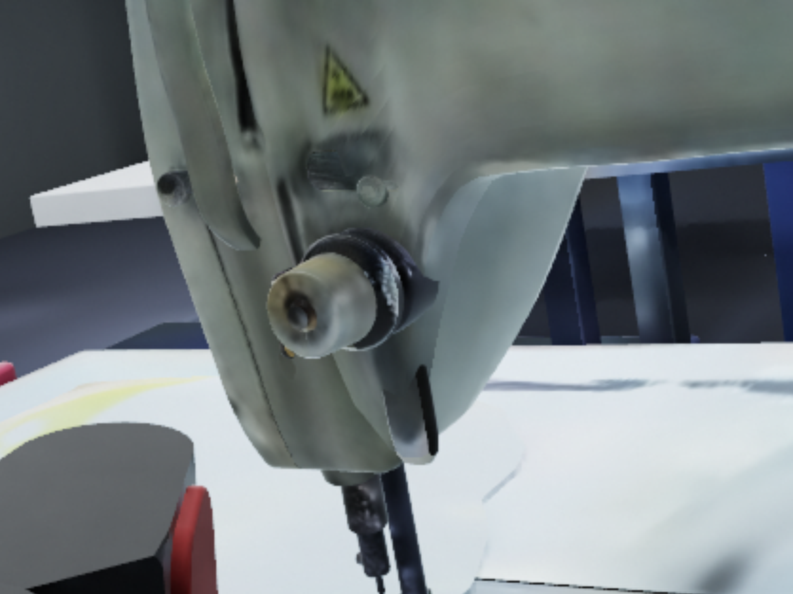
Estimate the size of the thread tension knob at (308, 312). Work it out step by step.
Actual size ≈ 2.3 cm
Endpoints: (273, 330), (369, 281)
Size in pixels = sqrt((369 - 273)^2 + (330 - 281)^2) = 108 px
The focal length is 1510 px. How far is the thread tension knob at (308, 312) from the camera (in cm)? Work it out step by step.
Distance from the camera = focal length * actual size / size in pixels = 1510 * 2.3 / 108 = 32.2 cm
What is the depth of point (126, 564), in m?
0.175
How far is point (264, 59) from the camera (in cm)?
33.3
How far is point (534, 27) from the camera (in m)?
0.299
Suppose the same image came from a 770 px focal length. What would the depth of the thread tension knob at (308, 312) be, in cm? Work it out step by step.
Distance from the camera = focal length * actual size / size in pixels = 770 * 2.3 / 108 = 16.4 cm
